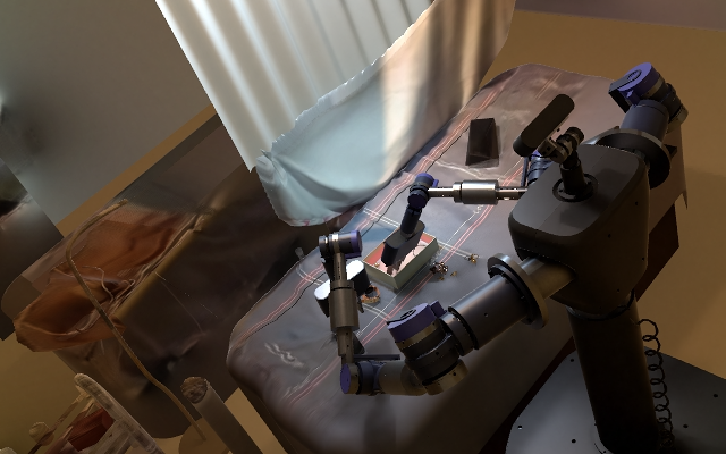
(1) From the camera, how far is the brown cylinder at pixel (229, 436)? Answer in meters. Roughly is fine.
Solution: Around 2.5 meters.
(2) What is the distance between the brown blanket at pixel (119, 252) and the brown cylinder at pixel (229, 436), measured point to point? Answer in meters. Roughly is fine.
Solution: Roughly 1.0 meters in a straight line.
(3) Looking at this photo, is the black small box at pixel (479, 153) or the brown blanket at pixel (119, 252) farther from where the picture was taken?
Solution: The brown blanket sits farther back.
